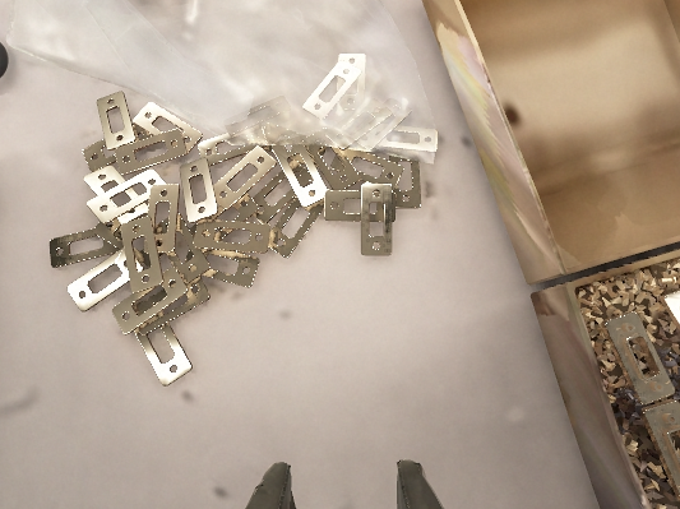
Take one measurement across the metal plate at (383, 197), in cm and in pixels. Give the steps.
Actual size ~ 3.8 cm
Edge pixels: (376, 182), (376, 256)
Size in the image = 256 - 182 = 74 px
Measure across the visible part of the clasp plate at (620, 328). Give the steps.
Actual size ~ 1.8 cm
Edge pixels: (620, 366), (654, 349)
Size in the image = sqrt((654 - 620)**2 + (366 - 349)**2) = 38 px
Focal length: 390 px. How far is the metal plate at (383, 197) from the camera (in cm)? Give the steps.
Depth = focal length * actual size / size in the image = 390 * 3.8 / 74 = 20.0 cm
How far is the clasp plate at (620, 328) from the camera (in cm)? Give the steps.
Depth = focal length * actual size / size in the image = 390 * 1.8 / 38 = 18.5 cm
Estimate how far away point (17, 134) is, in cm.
22.2
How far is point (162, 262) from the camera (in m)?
0.203
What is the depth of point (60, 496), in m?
0.177
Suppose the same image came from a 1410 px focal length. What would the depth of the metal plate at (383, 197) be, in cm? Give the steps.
Depth = focal length * actual size / size in the image = 1410 * 3.8 / 74 = 72.4 cm
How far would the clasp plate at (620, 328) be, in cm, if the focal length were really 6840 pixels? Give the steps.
Depth = focal length * actual size / size in the image = 6840 * 1.8 / 38 = 324.0 cm
